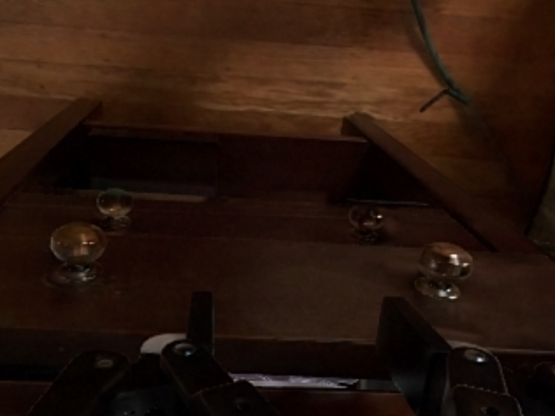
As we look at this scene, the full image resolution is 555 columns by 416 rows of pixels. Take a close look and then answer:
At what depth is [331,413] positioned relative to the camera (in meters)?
0.177

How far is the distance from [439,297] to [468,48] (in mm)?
653

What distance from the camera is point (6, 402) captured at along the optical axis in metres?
0.159

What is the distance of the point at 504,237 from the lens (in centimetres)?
41.5

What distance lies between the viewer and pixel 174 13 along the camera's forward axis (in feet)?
2.417

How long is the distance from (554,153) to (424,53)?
0.255 metres

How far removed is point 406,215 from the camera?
1.465 feet

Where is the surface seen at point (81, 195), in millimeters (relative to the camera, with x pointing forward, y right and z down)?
(409, -170, -9)

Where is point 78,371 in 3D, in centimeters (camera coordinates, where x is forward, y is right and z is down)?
(10.2, -4.5, 3.6)

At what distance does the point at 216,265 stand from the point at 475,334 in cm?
12.9

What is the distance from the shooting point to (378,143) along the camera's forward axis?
26.50 inches

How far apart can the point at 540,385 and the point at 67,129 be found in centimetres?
57.7

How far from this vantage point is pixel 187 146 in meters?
0.622

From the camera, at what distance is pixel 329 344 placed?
21.5 cm

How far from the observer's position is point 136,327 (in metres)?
0.205

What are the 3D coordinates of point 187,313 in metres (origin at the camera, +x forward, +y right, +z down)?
(0.221, -0.043, 0.049)
